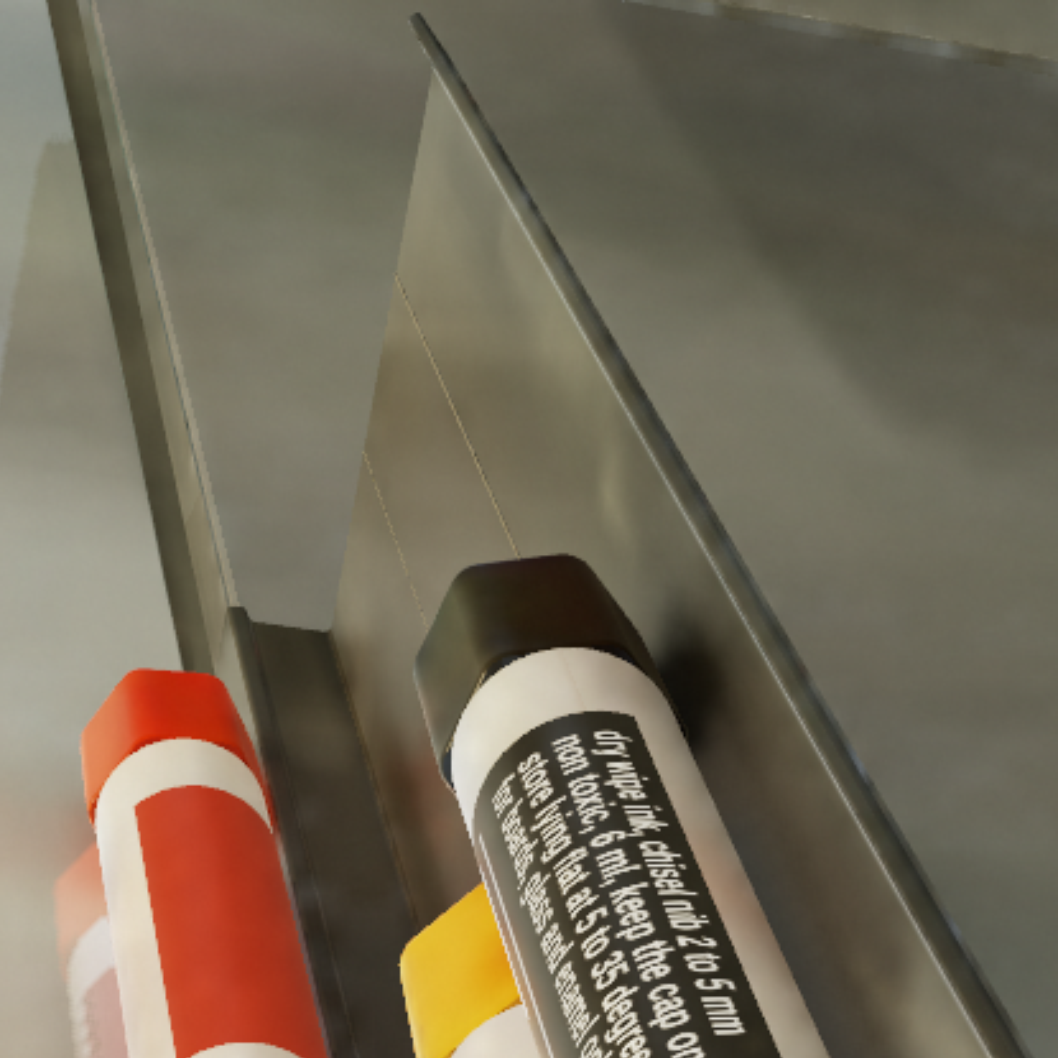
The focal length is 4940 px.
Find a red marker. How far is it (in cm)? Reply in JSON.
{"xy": [258, 1031], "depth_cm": 41.5}
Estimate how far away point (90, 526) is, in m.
0.611
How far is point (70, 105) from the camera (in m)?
0.881
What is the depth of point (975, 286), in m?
0.865
